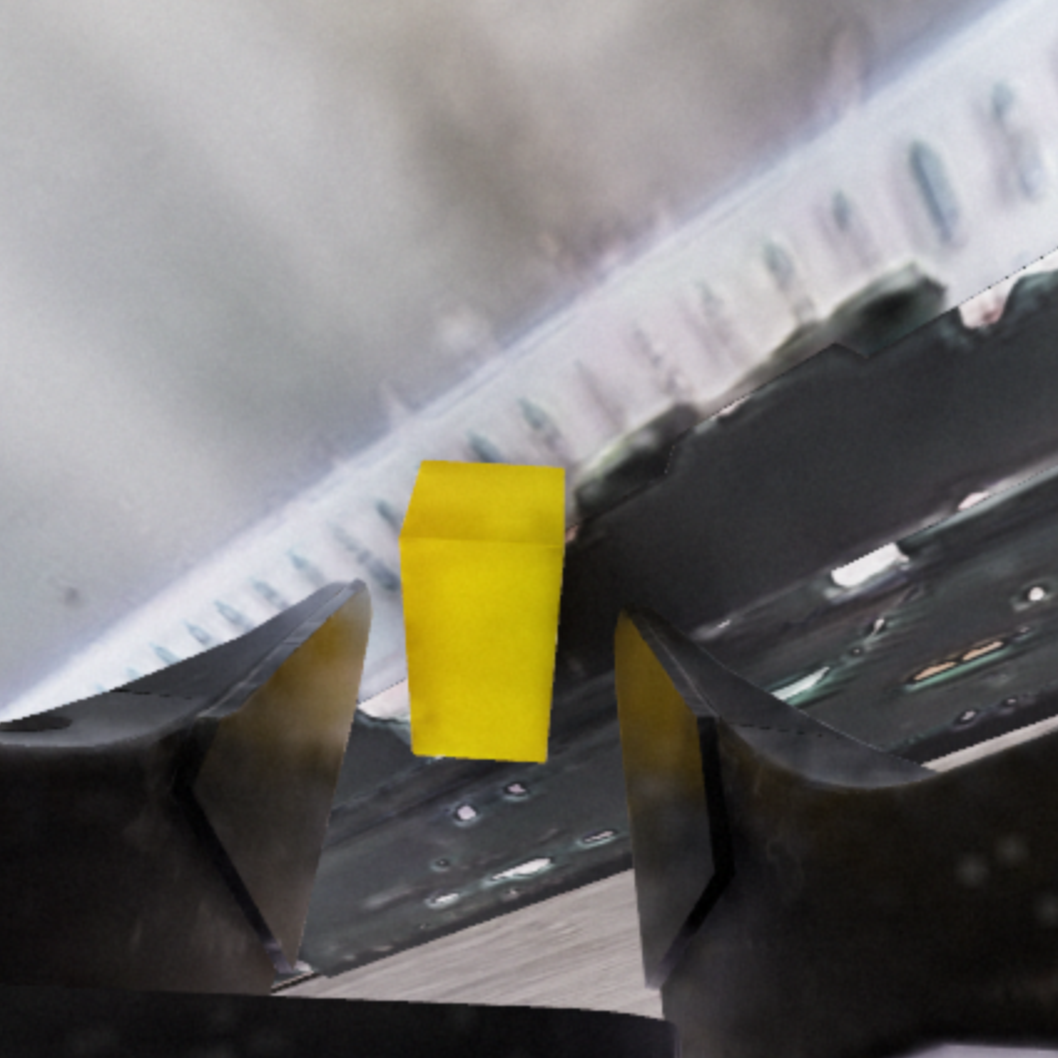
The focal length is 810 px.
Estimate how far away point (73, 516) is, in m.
0.15
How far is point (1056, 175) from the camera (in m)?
0.11
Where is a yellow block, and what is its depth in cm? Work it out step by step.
Position in the image: (456, 660)
Endpoints: (469, 756), (486, 463)
Size in the image = sqrt((486 - 469)^2 + (756 - 463)^2) = 293 px
Actual size ≈ 5.4 cm
Distance from the camera = focal length * actual size / size in the image = 810 * 5.4 / 293 = 14.9 cm
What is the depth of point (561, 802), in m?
0.20
